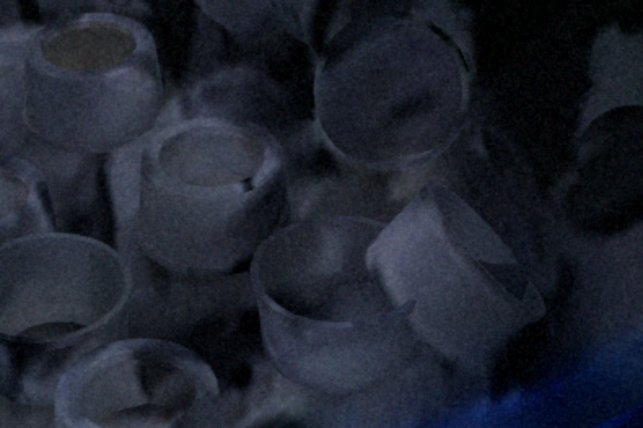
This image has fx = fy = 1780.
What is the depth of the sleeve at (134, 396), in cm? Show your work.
True size ~ 4.6 cm
Endpoints: (53, 396), (219, 396)
Apparent size = 219 - 53 = 166 px
Distance from the camera = focal length * true size / apparent size = 1780 * 4.6 / 166 = 49.3 cm
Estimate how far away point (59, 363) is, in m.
0.524
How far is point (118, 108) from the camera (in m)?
0.618
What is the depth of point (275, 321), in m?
0.513
